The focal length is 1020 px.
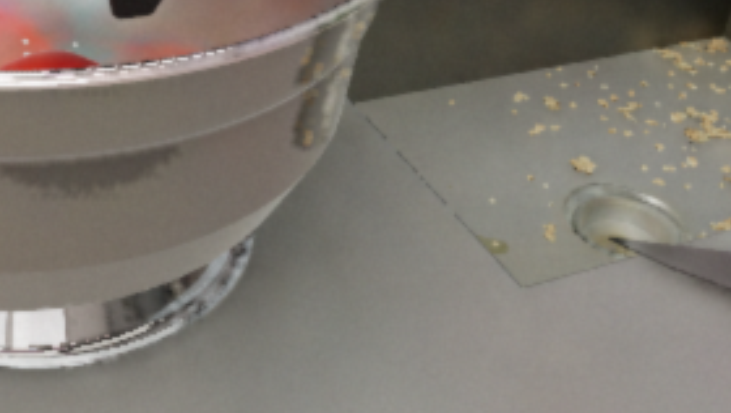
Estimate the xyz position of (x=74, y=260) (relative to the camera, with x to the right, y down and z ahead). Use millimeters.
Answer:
(-77, 14, 264)

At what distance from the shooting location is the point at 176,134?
248 mm

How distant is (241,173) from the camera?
27.8 centimetres

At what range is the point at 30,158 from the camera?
235 mm

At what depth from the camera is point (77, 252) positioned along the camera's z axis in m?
0.263

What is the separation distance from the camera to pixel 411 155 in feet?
2.647

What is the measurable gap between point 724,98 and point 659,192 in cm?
17.7

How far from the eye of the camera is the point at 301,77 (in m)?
0.267

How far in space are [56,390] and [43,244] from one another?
3.20 inches

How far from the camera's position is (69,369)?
0.328 metres

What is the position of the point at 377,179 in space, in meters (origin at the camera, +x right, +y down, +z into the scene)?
(0.004, -0.012, 0.436)

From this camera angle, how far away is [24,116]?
0.223 meters

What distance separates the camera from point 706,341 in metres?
0.388

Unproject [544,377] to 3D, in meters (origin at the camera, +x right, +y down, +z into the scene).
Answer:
(0.059, 0.057, 0.361)
